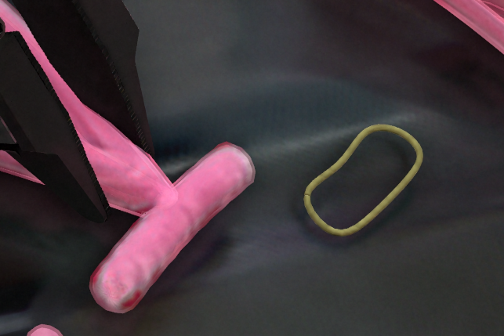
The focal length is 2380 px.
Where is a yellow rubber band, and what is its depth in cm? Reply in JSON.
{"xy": [377, 211], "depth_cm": 60.1}
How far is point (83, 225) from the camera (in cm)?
59.2
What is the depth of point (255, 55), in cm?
62.5
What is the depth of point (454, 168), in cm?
62.0
